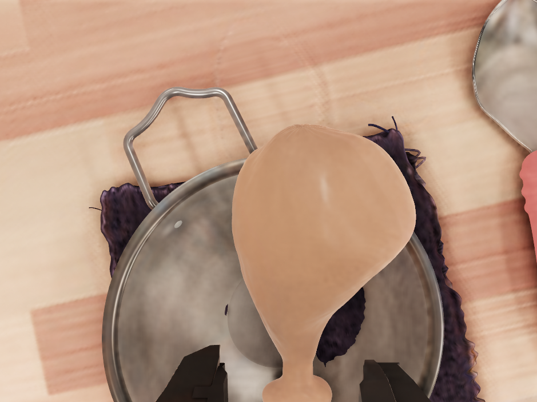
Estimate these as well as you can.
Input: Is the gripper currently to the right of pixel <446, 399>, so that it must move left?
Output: No.
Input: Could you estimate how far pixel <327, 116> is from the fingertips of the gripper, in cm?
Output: 10 cm.
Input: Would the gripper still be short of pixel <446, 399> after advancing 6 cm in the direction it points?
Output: No.
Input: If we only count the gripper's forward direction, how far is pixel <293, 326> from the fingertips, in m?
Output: 0.01 m.
